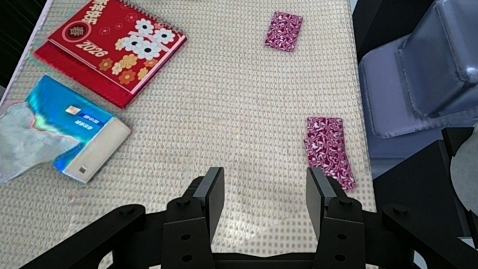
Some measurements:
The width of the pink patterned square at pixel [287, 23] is 5.7 cm.
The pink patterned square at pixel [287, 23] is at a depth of 54.5 cm.
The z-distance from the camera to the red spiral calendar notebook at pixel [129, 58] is 49.4 cm.
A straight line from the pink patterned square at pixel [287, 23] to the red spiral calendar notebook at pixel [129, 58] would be 29.0 cm long.
